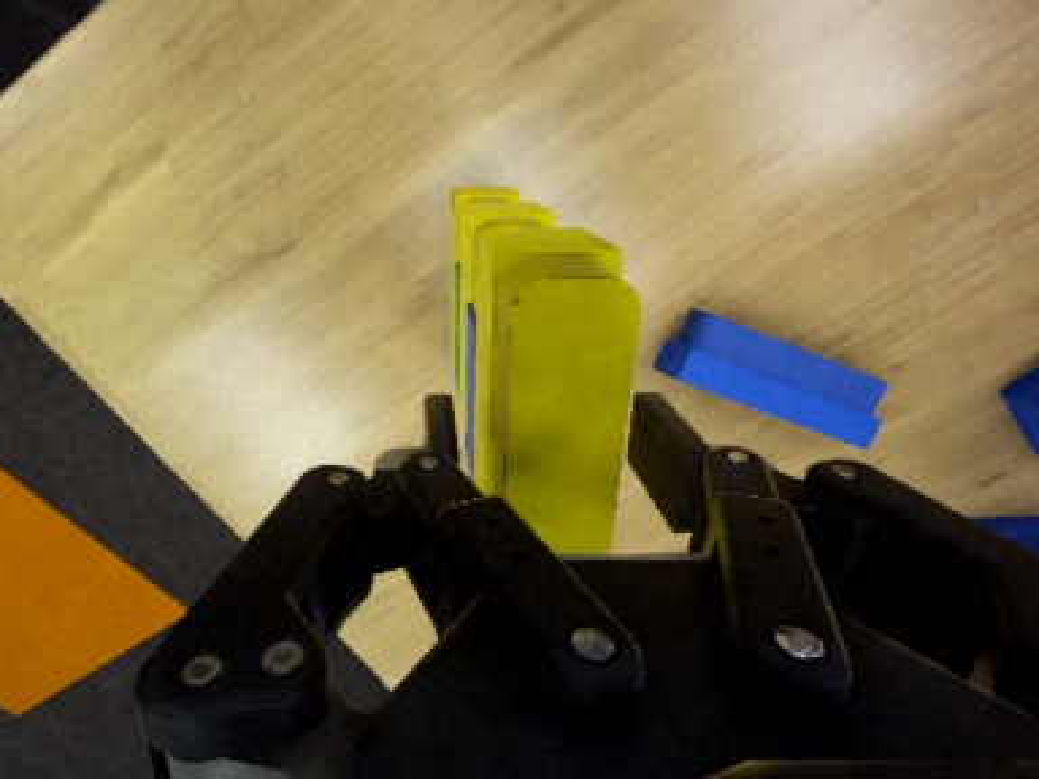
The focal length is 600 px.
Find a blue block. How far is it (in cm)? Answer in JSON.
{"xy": [1024, 396], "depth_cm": 35.7}
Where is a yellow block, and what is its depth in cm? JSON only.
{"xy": [566, 466], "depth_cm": 14.1}
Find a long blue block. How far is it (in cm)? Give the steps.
Location: (731, 363)
Edge pixels: (676, 340), (873, 413)
Apparent span = sqrt((873 - 676)**2 + (413 - 340)**2) = 210 px
Actual span ~ 12.2 cm
Depth = focal length * actual span / apparent span = 600 * 12.2 / 210 = 34.9 cm
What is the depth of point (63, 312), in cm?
33.7
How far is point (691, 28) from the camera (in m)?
0.289
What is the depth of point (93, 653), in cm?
145.8
